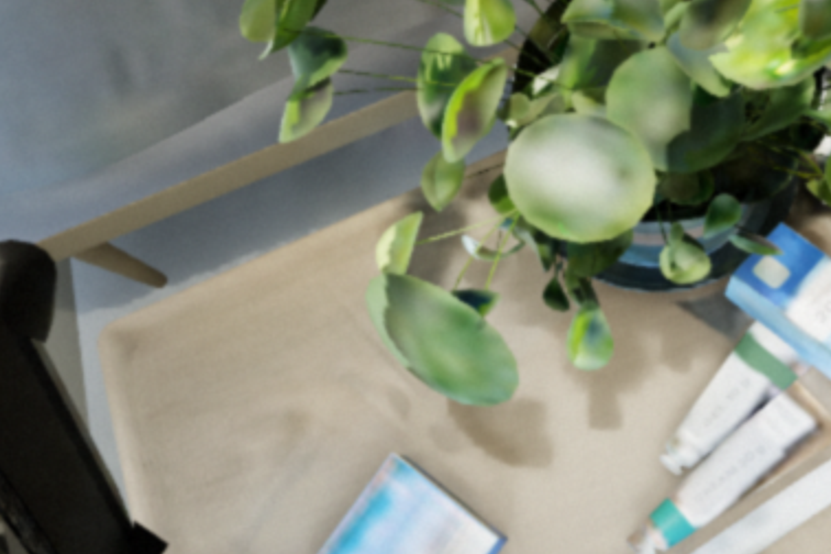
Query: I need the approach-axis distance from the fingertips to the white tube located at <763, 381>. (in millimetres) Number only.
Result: 199
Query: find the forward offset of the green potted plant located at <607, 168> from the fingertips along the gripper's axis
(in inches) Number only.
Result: 4.3
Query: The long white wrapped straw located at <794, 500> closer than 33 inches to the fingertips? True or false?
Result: True
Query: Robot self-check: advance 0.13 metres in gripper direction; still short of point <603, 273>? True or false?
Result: True
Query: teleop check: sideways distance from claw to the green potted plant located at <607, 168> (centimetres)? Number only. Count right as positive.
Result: 3.7
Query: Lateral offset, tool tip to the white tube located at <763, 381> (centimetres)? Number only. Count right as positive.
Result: 15.9
